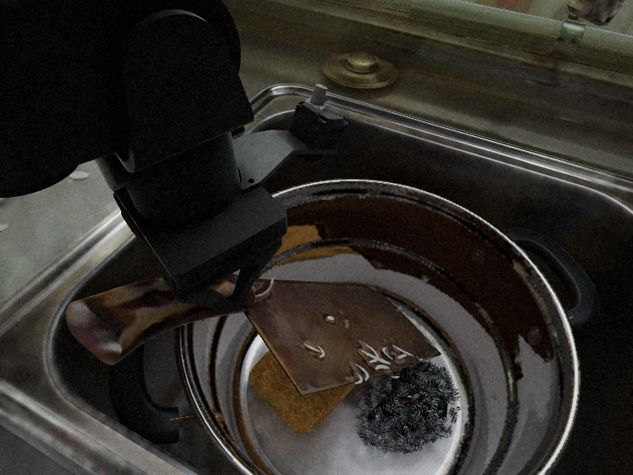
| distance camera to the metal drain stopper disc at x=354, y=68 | 454 mm. |
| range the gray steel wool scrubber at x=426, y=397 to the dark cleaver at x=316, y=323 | 132 mm. |
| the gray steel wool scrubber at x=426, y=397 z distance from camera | 382 mm. |
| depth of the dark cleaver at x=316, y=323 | 350 mm. |
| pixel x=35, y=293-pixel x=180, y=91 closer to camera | Pixel x=180, y=91. |
